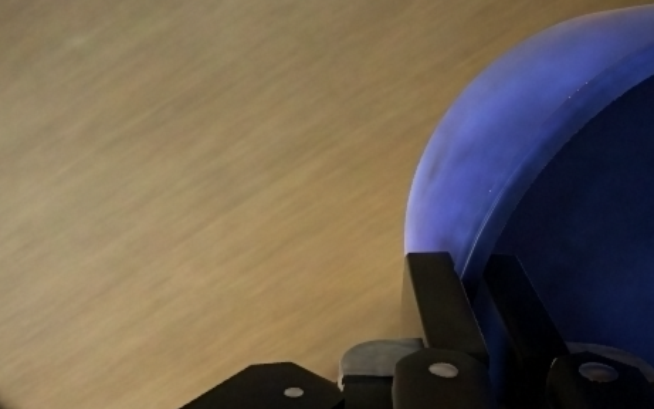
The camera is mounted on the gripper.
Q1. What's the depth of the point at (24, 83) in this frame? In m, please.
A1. About 0.286 metres

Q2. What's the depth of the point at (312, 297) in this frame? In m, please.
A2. About 0.336 metres

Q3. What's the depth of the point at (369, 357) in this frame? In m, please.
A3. About 0.136 metres

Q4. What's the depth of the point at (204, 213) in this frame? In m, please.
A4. About 0.315 metres

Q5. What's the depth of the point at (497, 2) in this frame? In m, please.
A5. About 0.308 metres

